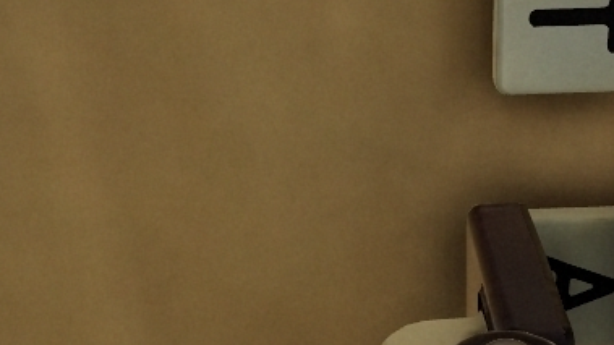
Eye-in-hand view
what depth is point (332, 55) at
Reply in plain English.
Its depth is about 6.4 inches.
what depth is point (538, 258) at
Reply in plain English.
Its depth is about 5.9 inches.
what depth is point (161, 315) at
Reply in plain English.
Its depth is about 7.0 inches.
